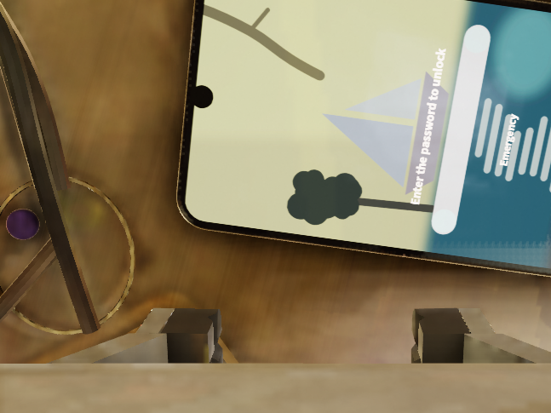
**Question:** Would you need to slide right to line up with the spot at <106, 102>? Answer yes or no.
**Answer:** no

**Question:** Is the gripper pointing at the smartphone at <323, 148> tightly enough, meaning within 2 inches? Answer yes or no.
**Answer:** yes

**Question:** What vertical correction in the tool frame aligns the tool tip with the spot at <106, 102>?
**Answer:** 2 inches up

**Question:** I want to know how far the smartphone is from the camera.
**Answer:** around 8 inches

